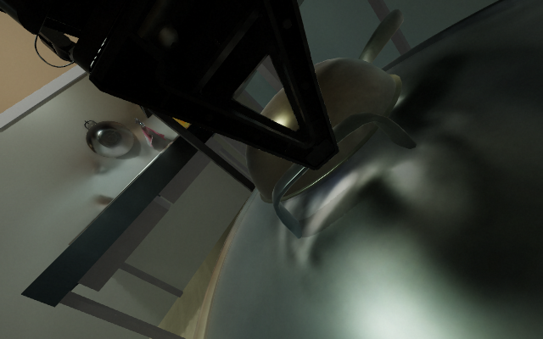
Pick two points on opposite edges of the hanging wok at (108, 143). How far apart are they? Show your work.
Actual size ≈ 27.4 cm
Edges: (108, 157), (109, 121)
Apparent size = sqrt((109 - 108)^2 + (157 - 121)^2) = 36 px
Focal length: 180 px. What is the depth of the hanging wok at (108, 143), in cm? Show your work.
Depth = focal length * actual size / apparent size = 180 * 27.4 / 36 = 137.0 cm
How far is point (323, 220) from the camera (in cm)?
12.3
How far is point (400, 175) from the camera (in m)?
0.101
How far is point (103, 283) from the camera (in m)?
0.929
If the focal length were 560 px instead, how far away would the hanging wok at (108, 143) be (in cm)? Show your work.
Depth = focal length * actual size / apparent size = 560 * 27.4 / 36 = 426.2 cm
